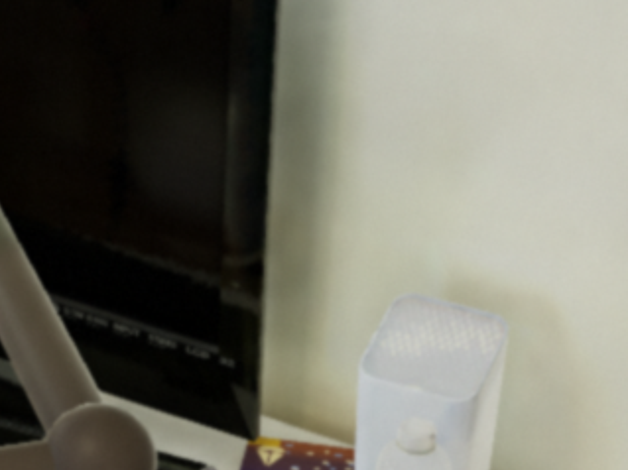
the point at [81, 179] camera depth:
2.1 m
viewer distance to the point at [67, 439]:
1.0 m
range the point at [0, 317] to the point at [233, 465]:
1.1 m
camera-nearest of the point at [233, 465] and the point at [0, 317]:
The point at [0, 317]
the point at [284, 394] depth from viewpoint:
2.3 m
